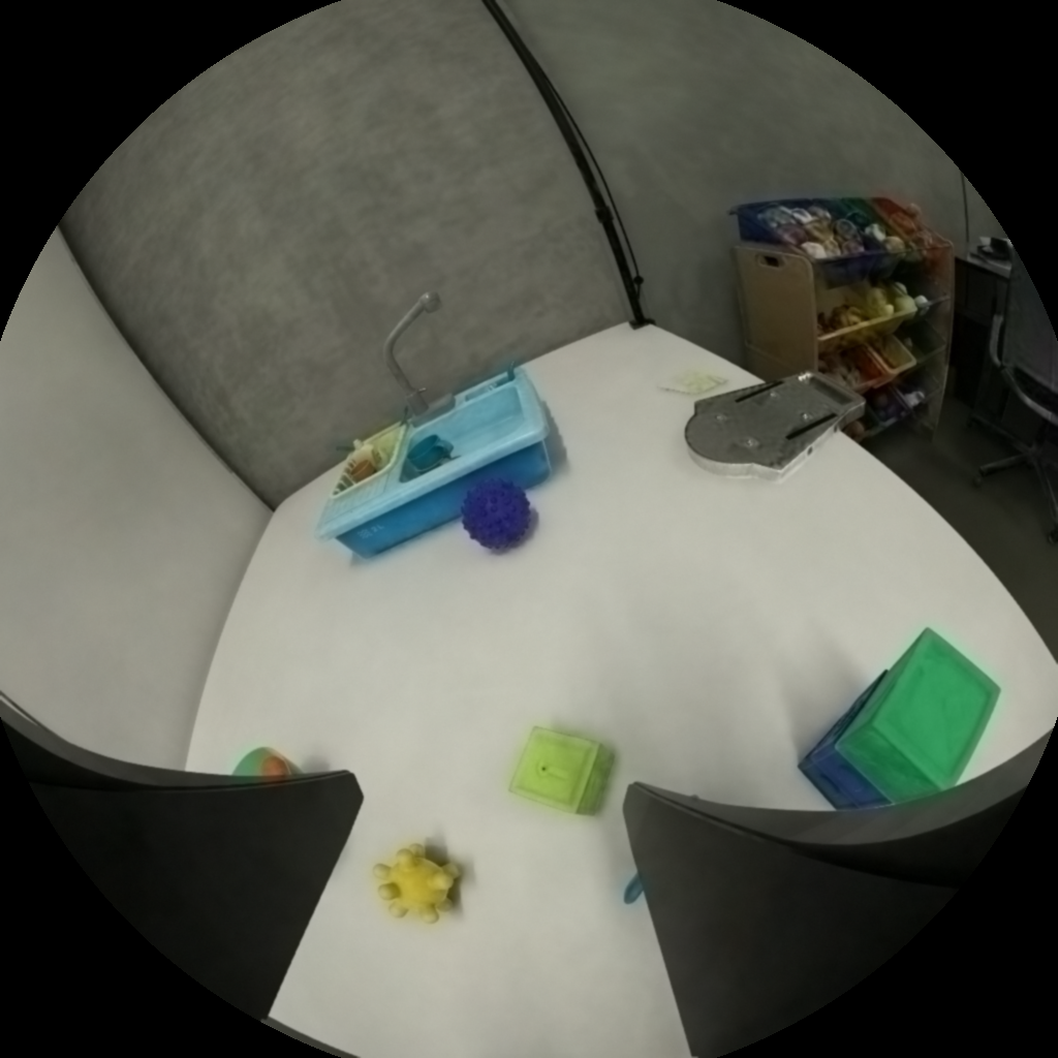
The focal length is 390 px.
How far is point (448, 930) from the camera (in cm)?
19.3
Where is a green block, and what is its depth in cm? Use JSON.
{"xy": [911, 729], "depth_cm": 8.1}
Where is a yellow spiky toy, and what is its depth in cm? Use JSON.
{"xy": [418, 894], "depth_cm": 18.9}
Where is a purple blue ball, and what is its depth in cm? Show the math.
Location: (495, 503)
Edge pixels: (492, 478), (499, 548)
Apparent span = √((499 − 492)² + (548 − 478)²) = 70 px
Physical span ≈ 8.4 cm
Distance from the camera = focal length × physical span / apparent span = 390 × 8.4 / 70 = 46.8 cm
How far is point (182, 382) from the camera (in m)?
0.731
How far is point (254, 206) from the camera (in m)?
0.515
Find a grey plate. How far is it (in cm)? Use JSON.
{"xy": [749, 418], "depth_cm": 43.5}
